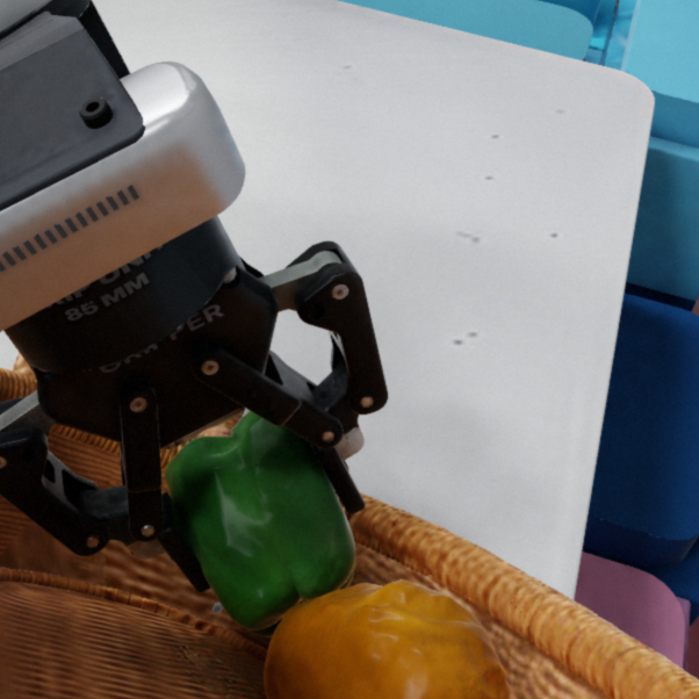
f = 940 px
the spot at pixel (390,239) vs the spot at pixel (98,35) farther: spot at pixel (390,239)
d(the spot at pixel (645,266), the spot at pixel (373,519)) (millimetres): 570
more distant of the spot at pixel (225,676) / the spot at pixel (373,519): spot at pixel (373,519)
